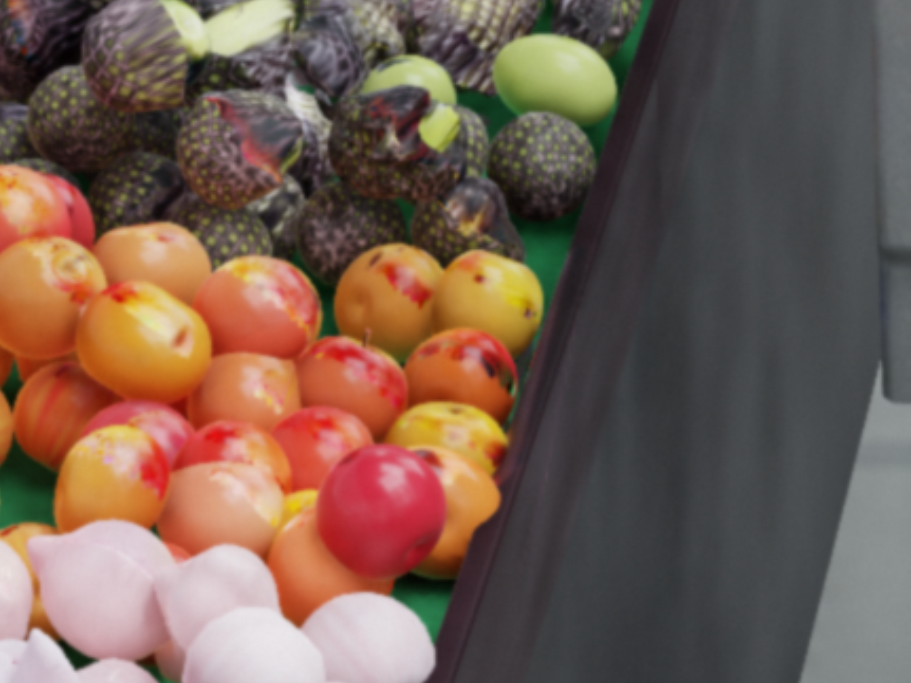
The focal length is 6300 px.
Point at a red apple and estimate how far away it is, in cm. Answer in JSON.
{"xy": [364, 529], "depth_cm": 370.7}
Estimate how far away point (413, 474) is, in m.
3.716
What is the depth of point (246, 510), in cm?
375.5
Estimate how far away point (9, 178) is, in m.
3.969
